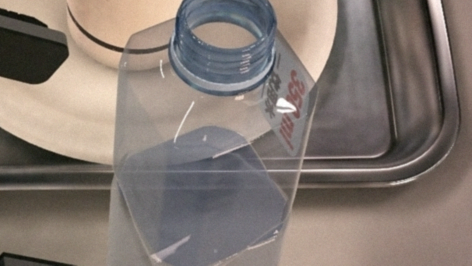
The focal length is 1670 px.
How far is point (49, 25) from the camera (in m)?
0.703
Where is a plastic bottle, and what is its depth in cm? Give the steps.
Pixel: (227, 186)
Opposite edges: (115, 119), (309, 130)
Size in pixels = sqrt((309 - 115)^2 + (130 - 119)^2) = 194 px
Actual size: about 6.4 cm
Depth = focal length * actual size / size in pixels = 1670 * 6.4 / 194 = 55.1 cm
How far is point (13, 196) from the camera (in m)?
0.664
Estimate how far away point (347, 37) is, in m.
0.721
